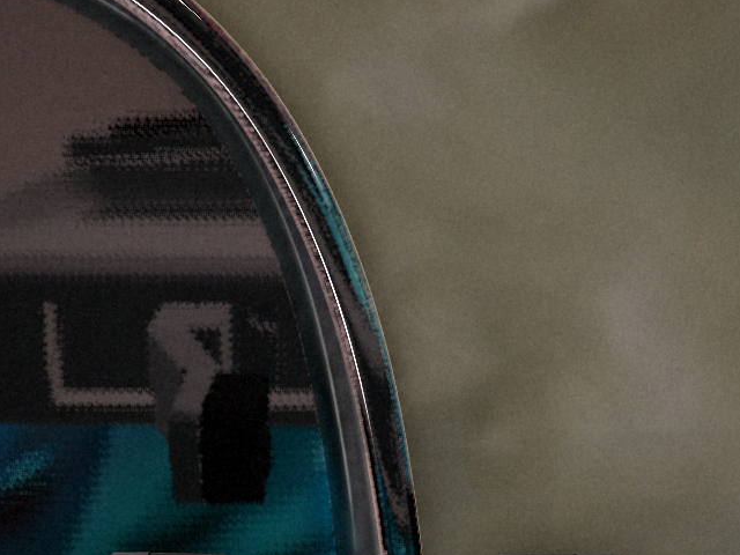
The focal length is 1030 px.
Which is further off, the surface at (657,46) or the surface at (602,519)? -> From the camera's viewpoint, the farther of the surface at (657,46) and the surface at (602,519) is the surface at (602,519).
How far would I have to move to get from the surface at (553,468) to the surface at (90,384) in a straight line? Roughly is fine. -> As the crow flies, the surface at (553,468) to the surface at (90,384) is 0.07 meters.
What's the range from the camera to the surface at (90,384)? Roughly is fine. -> The distance from the camera to the surface at (90,384) comes out to 0.14 meters.
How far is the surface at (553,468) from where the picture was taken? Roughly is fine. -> The z-distance from the camera to the surface at (553,468) is 0.15 meters.
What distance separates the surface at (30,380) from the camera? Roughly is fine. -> The estimated depth of the surface at (30,380) from the camera is 0.14 meters.
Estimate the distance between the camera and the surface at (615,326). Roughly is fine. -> The estimated depth of the surface at (615,326) from the camera is 0.14 meters.
